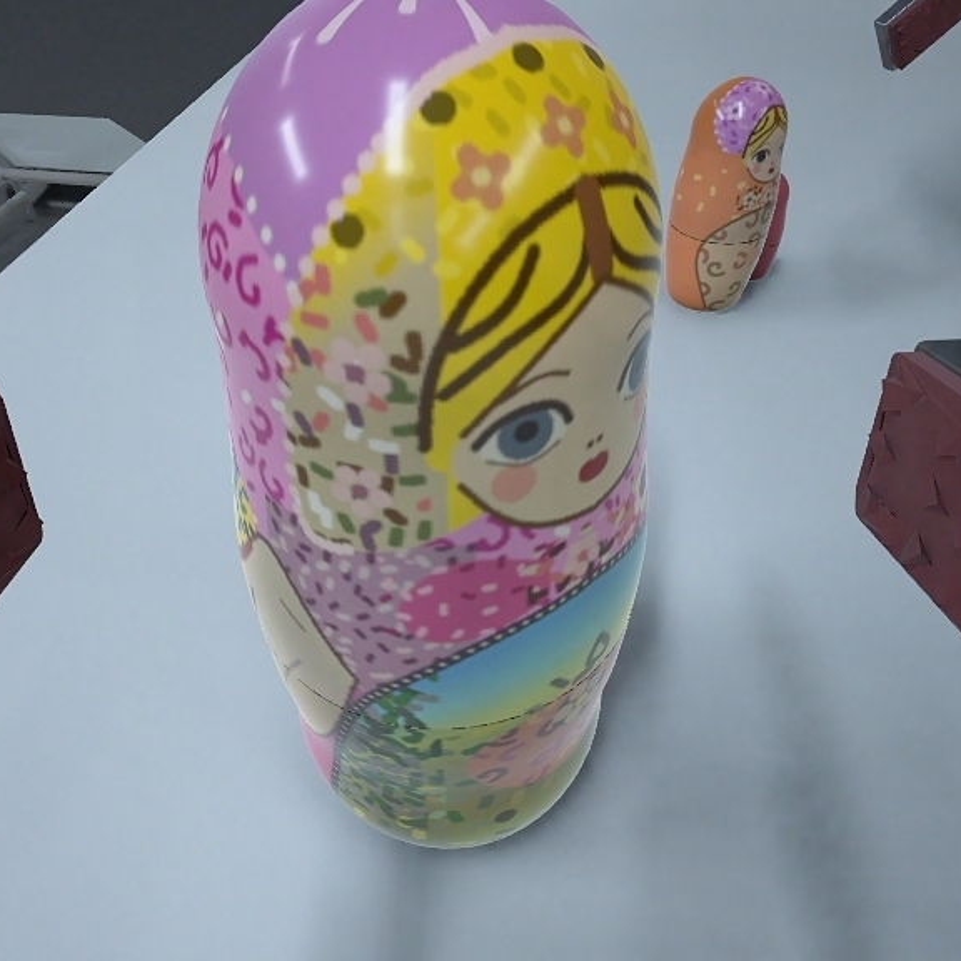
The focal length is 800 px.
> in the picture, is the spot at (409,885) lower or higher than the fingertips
lower
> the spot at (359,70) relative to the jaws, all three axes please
0.4 in to the left / 1.2 in up / 1.2 in forward
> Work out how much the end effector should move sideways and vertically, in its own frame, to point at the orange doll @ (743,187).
4.6 in to the right / 0.8 in down
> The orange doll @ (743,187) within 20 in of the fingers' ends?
yep
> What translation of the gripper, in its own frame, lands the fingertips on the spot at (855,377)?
6.4 in to the right / 3.4 in down / 9.1 in forward
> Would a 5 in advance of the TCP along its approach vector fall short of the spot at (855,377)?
yep
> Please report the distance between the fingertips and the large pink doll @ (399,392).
roughly 0.9 in
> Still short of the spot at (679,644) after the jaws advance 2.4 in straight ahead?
yep
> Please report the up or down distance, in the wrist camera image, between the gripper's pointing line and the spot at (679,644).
4.7 in down
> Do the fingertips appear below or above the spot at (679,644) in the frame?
above
